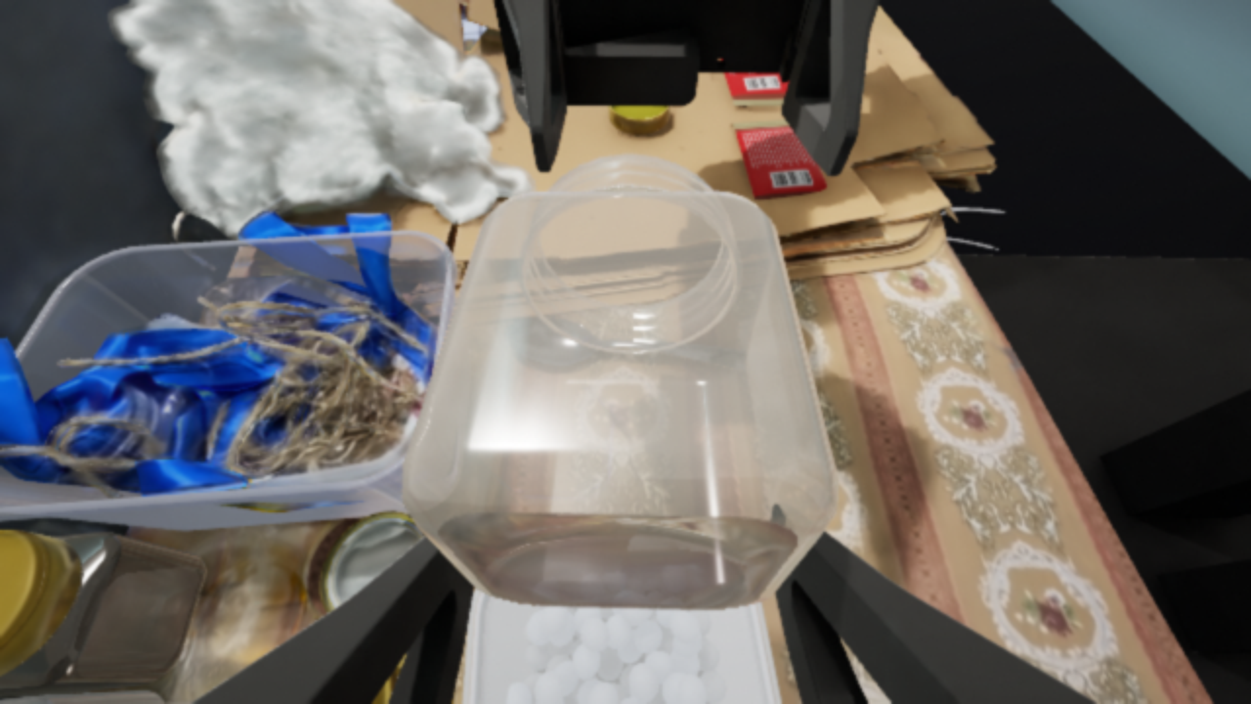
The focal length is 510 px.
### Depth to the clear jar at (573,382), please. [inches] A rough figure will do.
3 inches

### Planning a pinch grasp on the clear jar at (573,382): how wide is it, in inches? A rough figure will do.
2 inches

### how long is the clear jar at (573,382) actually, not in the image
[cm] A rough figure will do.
9 centimetres

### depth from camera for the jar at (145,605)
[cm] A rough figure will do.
24 centimetres

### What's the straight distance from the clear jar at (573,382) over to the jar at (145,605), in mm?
308 millimetres

